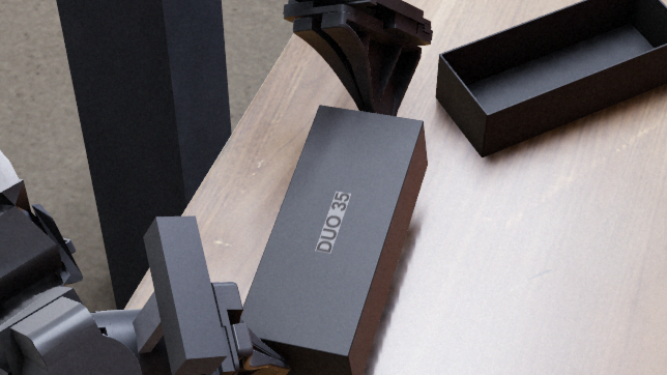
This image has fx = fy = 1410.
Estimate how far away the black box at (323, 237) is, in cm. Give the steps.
Real size ≈ 9.6 cm
Edges: (274, 222), (397, 261)
Size in pixels = √((397 − 274)² + (261 − 222)²) = 129 px
Depth = focal length × real size ÷ size in pixels = 1410 × 9.6 ÷ 129 = 104.9 cm
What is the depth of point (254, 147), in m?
1.165
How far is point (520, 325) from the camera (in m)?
1.045
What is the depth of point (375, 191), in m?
1.021
